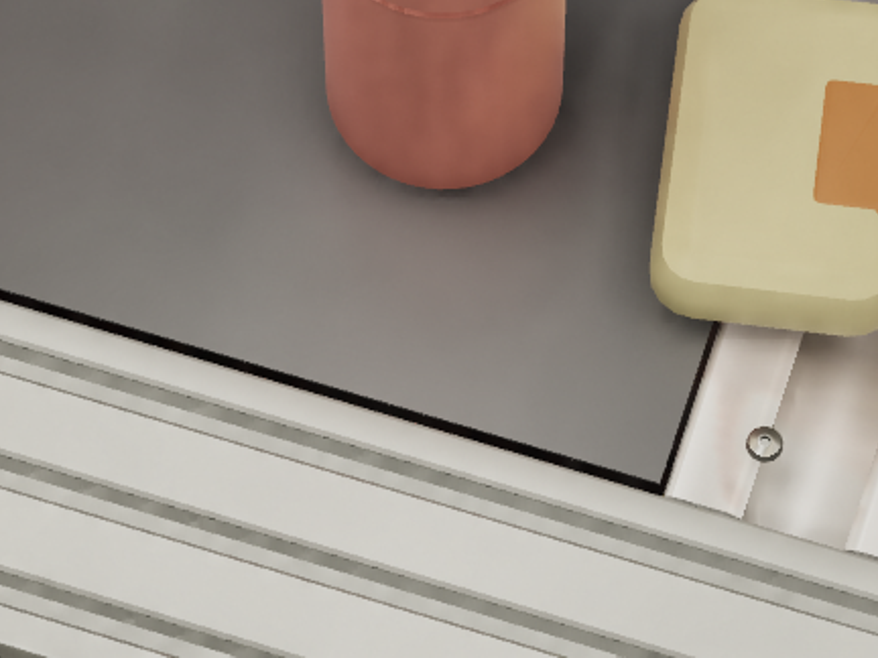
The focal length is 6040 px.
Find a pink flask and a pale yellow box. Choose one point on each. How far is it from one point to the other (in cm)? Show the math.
Pink flask: at (509, 63), depth ≈ 151.3 cm
Pale yellow box: at (765, 224), depth ≈ 153.4 cm
Difference across the image ≈ 7.7 cm
Depth difference = 153.4 − 151.3 = 2.1 cm
Total distance = √(difference across the image² + depth difference²) = √(7.7² + 2.1²) = 8.0 cm
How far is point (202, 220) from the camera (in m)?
1.570
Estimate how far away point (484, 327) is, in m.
1.554
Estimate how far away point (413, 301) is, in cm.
155.8
